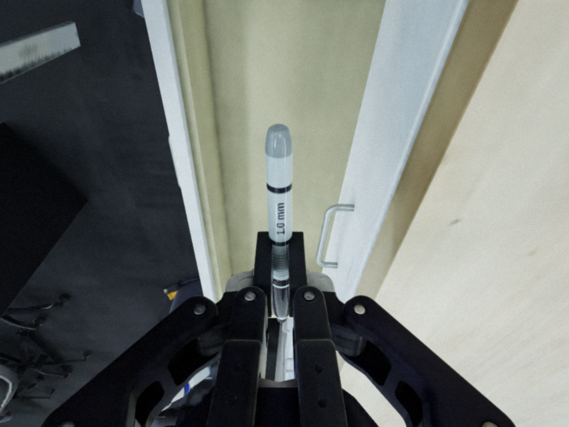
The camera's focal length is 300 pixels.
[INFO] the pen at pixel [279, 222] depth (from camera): 5 inches
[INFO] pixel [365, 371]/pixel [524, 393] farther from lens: pixel [524, 393]
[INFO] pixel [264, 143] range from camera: 19 inches
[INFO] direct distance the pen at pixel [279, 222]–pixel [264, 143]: 15 inches
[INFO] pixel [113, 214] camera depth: 55 inches
